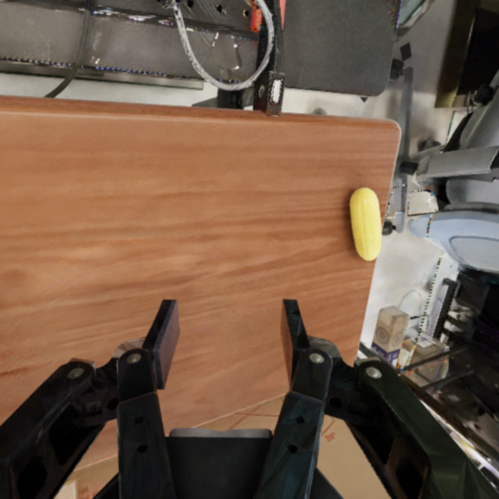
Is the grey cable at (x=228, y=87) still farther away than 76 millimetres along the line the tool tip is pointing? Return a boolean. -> true
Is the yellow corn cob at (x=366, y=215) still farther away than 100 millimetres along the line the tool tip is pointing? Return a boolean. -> true
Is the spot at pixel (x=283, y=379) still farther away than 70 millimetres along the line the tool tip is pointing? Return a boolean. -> true
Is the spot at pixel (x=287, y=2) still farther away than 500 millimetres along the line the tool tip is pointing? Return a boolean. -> false
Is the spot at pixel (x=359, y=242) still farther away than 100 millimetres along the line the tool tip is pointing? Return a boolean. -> true
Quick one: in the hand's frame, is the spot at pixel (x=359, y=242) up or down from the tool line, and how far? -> Move the gripper 41 millimetres down.
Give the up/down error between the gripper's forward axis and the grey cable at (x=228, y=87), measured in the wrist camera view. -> Target offset 113 millimetres up.
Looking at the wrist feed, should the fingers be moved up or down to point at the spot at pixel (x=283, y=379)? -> Go down.
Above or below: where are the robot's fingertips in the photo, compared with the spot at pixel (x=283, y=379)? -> In the photo, the robot's fingertips are above the spot at pixel (x=283, y=379).
